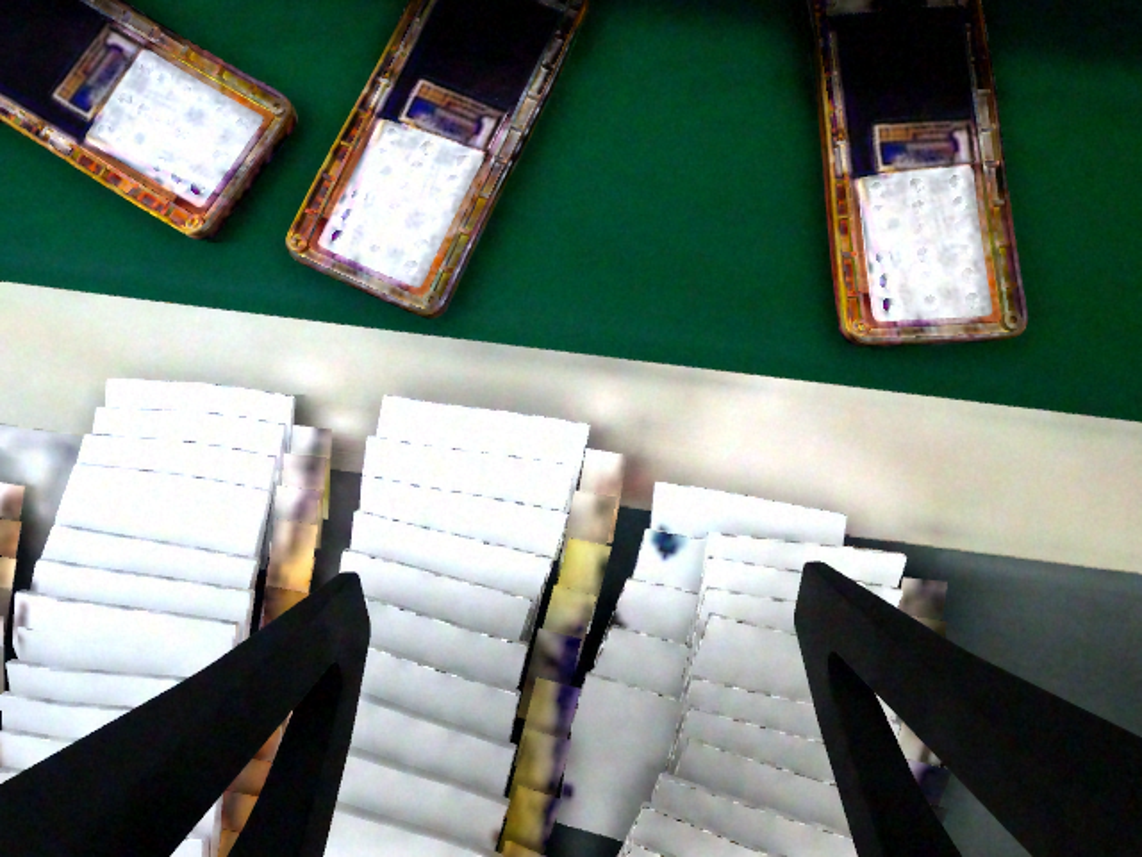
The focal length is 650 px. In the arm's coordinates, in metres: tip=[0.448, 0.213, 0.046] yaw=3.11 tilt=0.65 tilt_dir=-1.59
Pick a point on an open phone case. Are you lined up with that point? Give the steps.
Open phone case: at (918, 122)
Going straight down, the gripper lands at: (581, 563)
Error right in the picture ~ 0.108 m
Error up in the picture ~ 0.133 m
Picture right, in the arm's axes = (cos(yaw), sin(yaw)) = (cos(3.11), sin(3.11)) = (-1.000, 0.032)
Picture up, in the arm's axes = (-sin(yaw), cos(yaw)) = (-0.032, -1.000)
Move = error right * picture right + error up * picture up = 0.108 * (-1.000, 0.032) + 0.133 * (-0.032, -1.000) = (-0.112, -0.130) m
New position = tip + move = (0.448, 0.213) + (-0.112, -0.130) = (0.336, 0.083) m
Distance to move = sqrt((-0.112)**2 + (-0.130)**2) = 0.172 m
Lined up (within 0.02 m)? 0.172 >= 0.02, so no
